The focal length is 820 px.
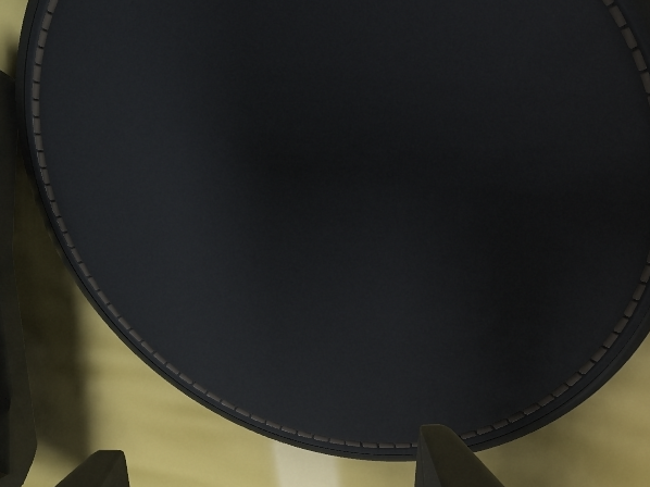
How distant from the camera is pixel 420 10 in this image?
116mm

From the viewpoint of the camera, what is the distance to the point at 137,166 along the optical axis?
0.471 ft

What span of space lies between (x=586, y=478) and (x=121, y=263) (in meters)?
0.095

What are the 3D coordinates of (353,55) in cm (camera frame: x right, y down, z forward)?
(0.4, -2.8, 12.2)

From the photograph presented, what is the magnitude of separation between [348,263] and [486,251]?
0.077 ft

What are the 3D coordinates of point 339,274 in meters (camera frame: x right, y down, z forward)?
(0.002, 0.005, 0.141)

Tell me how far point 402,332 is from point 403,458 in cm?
2.9

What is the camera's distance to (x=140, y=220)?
0.149m

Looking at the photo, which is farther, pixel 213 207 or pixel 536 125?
pixel 213 207

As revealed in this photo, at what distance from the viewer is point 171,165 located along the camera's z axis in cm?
14.1

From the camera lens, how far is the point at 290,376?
15.5 cm

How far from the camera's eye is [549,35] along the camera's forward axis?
0.112 metres

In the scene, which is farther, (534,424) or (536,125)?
(534,424)

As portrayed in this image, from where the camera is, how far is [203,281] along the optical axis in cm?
15.1

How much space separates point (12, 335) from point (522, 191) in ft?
0.323

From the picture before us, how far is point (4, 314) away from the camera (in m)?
0.153

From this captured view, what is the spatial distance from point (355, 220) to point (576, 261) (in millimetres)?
35

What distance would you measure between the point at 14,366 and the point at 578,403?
104mm

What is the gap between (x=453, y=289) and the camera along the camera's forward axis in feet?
0.443

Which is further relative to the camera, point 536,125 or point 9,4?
point 9,4

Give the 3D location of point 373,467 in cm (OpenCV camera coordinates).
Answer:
(1.0, 4.5, 16.5)
